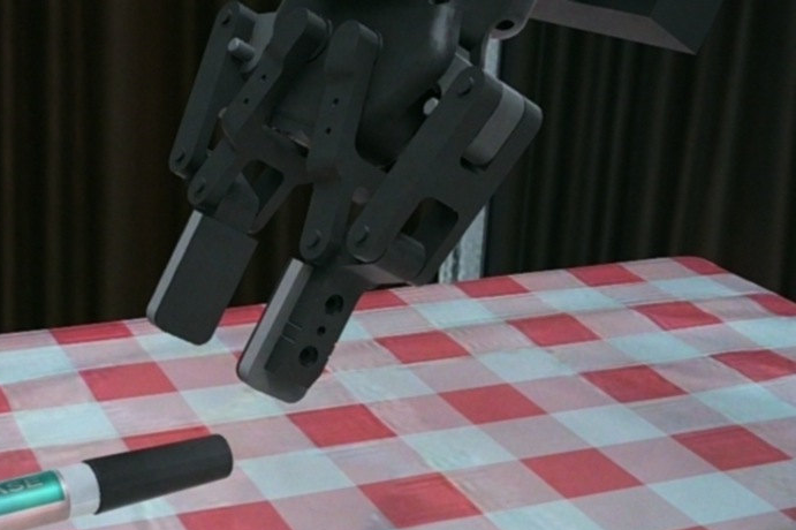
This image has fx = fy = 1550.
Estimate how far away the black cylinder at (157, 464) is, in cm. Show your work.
Physical size ≈ 1.5 cm
Endpoints: (153, 446), (165, 495)
Size in pixels = √((165 - 153)² + (495 - 446)²) = 50 px
Depth = focal length · physical size / size in pixels = 1550 · 1.5 / 50 = 46.5 cm
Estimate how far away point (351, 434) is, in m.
0.712
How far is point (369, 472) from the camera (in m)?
0.675
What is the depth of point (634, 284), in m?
0.937
